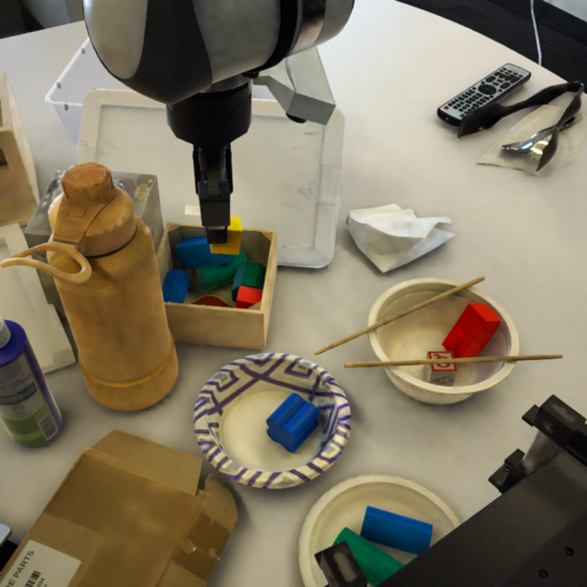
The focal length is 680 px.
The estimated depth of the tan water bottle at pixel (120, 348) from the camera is 0.619 metres.
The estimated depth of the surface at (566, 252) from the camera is 0.871 metres.
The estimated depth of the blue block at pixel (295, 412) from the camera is 0.656 metres.
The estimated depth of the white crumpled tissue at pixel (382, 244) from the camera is 0.835 metres.
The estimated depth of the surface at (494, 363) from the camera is 0.711 metres.
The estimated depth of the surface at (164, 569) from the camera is 0.539 metres.
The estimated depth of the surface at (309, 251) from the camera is 0.832 metres.
